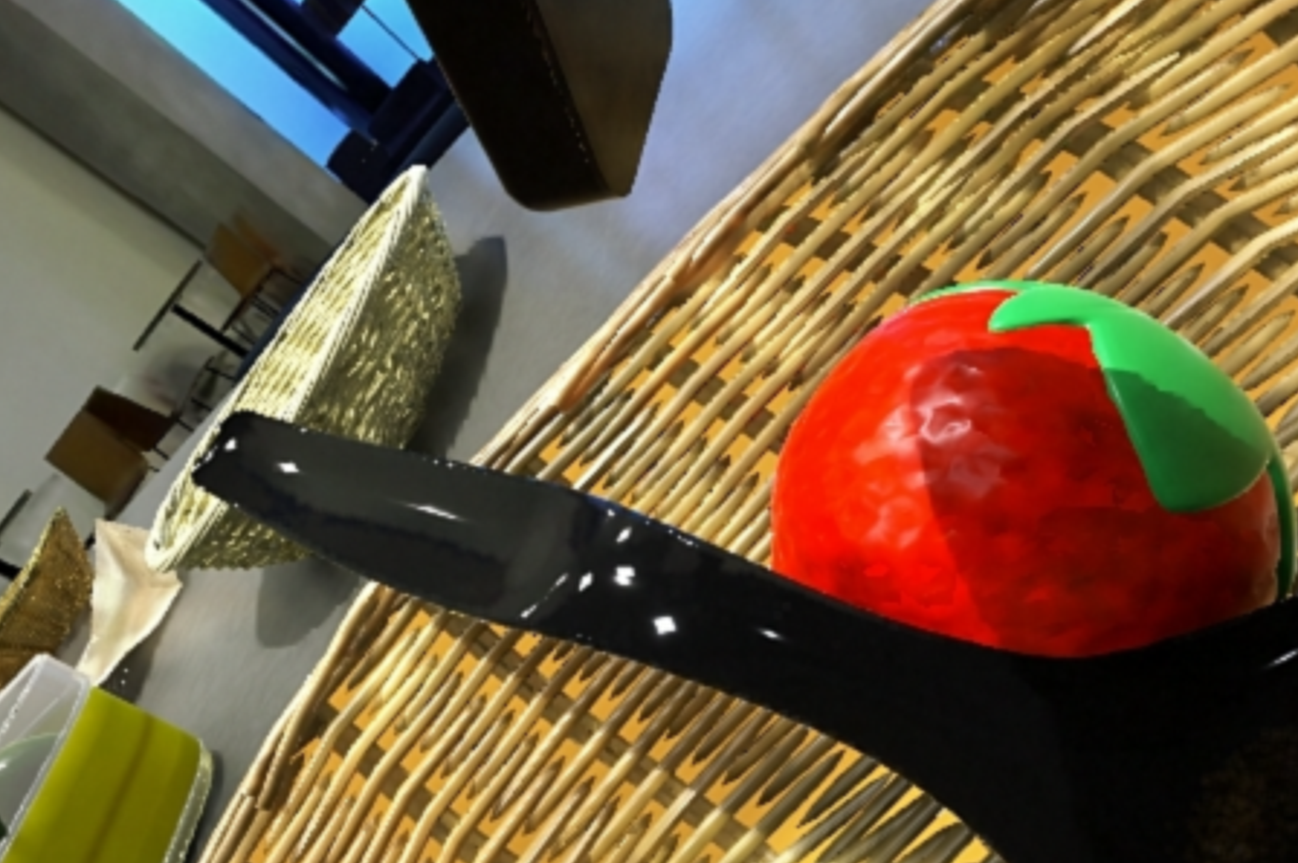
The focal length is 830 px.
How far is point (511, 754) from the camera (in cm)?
11.1
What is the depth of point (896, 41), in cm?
10.0
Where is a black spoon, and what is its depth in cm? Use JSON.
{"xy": [1232, 780], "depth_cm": 6.1}
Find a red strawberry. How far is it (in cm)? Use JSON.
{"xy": [966, 438], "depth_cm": 6.7}
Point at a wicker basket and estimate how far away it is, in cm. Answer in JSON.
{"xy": [4, 638], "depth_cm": 78.1}
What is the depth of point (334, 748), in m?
0.113
